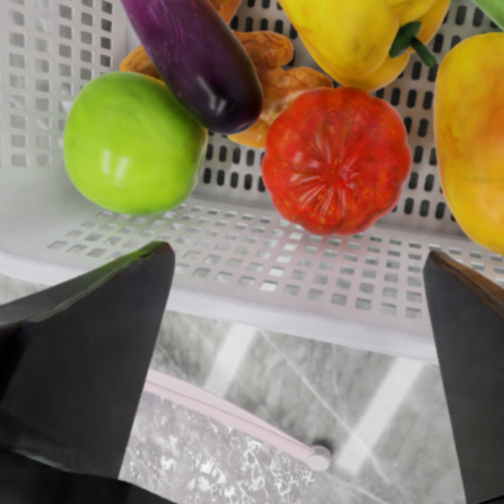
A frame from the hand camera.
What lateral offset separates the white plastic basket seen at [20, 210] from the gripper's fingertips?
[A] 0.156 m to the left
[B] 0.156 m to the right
A
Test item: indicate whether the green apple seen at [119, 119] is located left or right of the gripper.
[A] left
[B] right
A
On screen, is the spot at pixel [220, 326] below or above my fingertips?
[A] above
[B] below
B
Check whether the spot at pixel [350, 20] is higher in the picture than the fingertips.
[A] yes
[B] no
A
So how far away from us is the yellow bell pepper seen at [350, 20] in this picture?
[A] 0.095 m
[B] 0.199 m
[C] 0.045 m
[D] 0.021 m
B
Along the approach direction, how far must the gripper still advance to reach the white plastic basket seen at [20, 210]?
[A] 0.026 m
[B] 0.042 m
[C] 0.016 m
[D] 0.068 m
D
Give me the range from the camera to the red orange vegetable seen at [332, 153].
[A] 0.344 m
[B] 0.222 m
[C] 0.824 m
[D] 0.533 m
B
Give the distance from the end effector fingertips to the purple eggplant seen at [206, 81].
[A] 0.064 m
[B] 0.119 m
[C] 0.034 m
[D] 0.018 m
B
